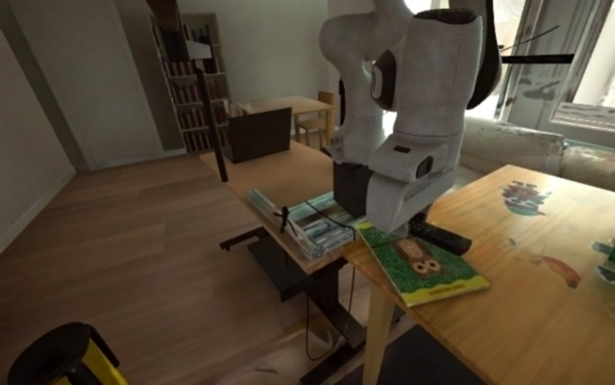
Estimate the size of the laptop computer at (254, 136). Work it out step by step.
Actual span: about 35.7 cm
Edge pixels: (230, 141), (291, 130)
Span in pixels = sqrt((291 - 230)^2 + (141 - 130)^2) = 62 px
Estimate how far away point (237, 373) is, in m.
1.183
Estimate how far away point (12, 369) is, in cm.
27.0
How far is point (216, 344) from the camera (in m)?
1.313
